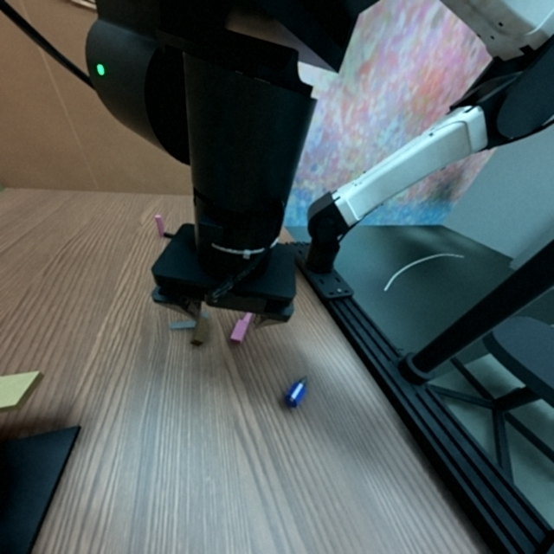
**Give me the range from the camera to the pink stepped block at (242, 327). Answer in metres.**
0.299 metres

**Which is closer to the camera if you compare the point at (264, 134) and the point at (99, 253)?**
the point at (264, 134)

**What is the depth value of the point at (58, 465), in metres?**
0.167 metres

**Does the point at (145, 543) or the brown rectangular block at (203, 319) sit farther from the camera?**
the brown rectangular block at (203, 319)

